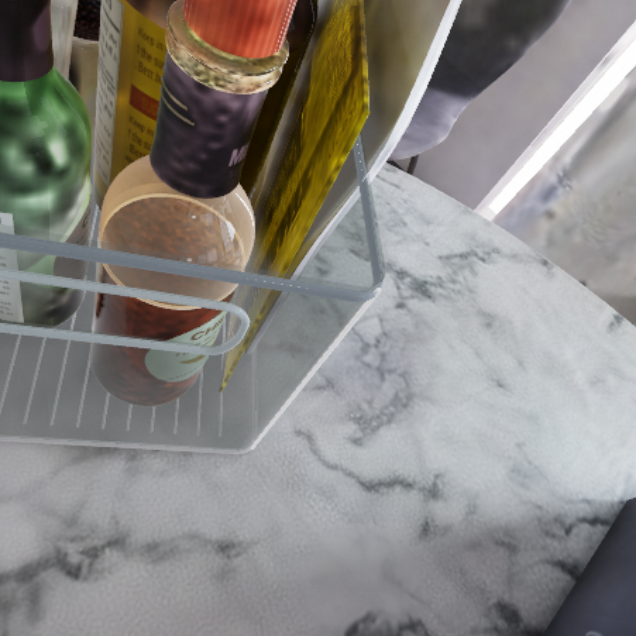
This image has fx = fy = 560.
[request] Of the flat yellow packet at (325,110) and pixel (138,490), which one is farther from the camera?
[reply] Pixel (138,490) is deeper.
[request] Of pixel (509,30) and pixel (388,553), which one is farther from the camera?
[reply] Pixel (509,30) is deeper.
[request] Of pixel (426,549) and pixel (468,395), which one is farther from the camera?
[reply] Pixel (468,395) is deeper.
